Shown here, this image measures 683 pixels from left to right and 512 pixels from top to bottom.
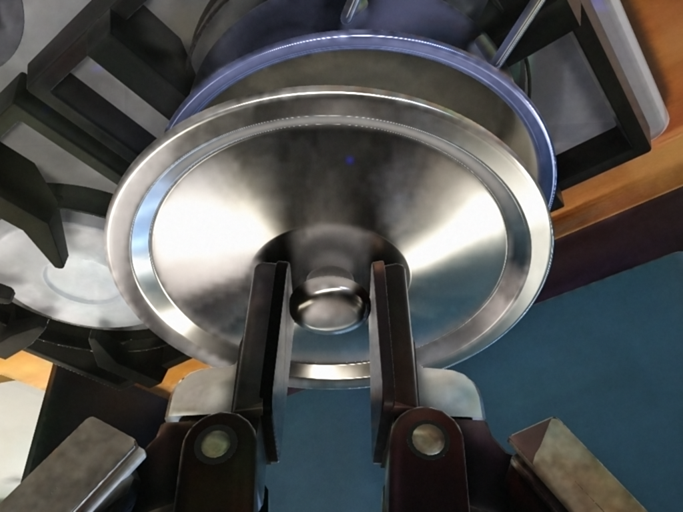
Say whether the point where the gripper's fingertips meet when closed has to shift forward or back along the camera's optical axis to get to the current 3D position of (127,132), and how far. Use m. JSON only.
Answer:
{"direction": "forward", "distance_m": 0.053}

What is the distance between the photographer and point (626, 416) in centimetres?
17.3

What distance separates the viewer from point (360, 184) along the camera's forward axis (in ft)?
0.38

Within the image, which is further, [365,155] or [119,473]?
[365,155]

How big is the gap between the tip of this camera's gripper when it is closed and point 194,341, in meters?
0.04

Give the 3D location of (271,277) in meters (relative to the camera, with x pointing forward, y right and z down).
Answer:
(0.124, -0.015, 0.004)

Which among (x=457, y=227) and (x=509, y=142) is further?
(x=509, y=142)

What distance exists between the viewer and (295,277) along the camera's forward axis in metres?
0.13

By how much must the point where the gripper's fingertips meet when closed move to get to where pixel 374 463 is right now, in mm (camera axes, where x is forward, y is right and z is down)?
(-21, 9, 32)

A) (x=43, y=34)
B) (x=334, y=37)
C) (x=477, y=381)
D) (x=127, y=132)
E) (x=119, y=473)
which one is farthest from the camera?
(x=477, y=381)

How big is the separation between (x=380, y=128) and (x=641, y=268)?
130 millimetres

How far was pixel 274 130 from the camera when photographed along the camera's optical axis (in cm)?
10.9

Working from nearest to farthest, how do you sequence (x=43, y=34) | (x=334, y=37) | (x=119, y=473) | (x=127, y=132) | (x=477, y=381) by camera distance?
(x=119, y=473), (x=334, y=37), (x=43, y=34), (x=127, y=132), (x=477, y=381)

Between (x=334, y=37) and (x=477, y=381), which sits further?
(x=477, y=381)

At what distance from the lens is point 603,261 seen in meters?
0.24

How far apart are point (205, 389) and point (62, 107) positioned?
0.362 feet

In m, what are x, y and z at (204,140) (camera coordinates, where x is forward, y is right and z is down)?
(0.106, -0.025, -0.021)

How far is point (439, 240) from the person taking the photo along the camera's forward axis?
12.8cm

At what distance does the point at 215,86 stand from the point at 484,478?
0.09m

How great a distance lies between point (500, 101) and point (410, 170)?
0.06 meters

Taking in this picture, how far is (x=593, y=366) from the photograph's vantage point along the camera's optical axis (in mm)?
188

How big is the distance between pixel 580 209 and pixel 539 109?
75mm

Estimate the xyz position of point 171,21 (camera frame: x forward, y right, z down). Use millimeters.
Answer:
(165, -47, -65)

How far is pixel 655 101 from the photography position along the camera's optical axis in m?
0.19

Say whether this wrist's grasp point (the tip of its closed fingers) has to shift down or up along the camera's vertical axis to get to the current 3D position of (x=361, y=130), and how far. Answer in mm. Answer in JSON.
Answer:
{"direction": "up", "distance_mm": 31}

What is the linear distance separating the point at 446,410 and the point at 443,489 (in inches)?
0.70

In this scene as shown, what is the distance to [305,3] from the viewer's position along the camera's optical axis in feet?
0.42
